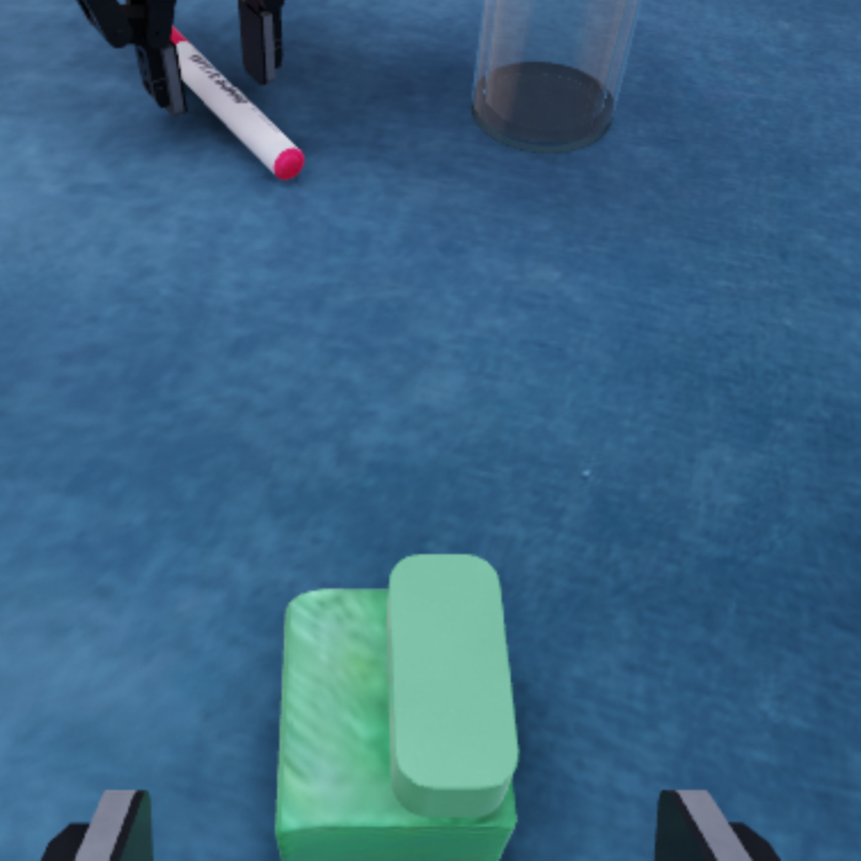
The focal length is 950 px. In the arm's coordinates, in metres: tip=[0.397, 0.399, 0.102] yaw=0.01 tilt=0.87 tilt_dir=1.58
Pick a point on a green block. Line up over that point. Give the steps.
Green block: at (438, 759)
Going straight down, the gripper lands: below the picture
Error right in the picture ≈ 0.011 m
Error up in the picture ≈ 0.026 m
Picture right, in the arm's axes = (cos(yaw), sin(yaw)) = (cos(0.01), sin(0.01)) = (1.000, 0.010)
Picture up, in the arm's axes = (-sin(yaw), cos(yaw)) = (-0.010, 1.000)
Move = error right · picture right + error up · picture up = 0.011 · (1.000, 0.010) + 0.026 · (-0.010, 1.000) = (0.011, 0.026) m
Target = tip + move = (0.397, 0.399) + (0.011, 0.026) = (0.408, 0.425) m
Length of the move = √(0.011² + 0.026²) = 0.028 m
Lined up before the move (within 0.02 m)? 0.028 ≥ 0.02, so no
